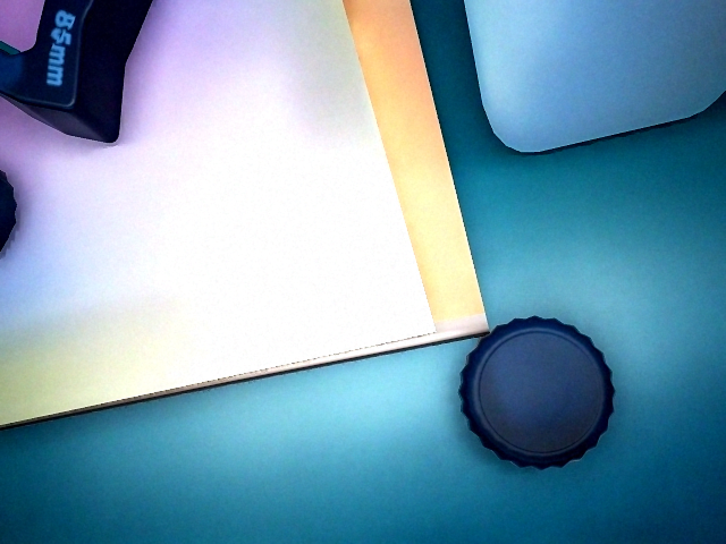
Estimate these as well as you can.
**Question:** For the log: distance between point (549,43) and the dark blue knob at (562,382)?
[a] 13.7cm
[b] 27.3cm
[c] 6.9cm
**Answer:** c

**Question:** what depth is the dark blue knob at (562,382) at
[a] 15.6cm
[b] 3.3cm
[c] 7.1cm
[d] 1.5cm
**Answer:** a

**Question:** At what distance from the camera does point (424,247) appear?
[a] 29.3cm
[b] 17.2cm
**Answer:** b

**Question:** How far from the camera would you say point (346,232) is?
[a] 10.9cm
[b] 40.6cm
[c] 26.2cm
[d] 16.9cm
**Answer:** d

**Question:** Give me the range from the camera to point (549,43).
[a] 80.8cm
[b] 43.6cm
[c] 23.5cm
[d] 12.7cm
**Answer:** d

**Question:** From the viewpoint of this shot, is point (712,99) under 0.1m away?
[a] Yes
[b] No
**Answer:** b

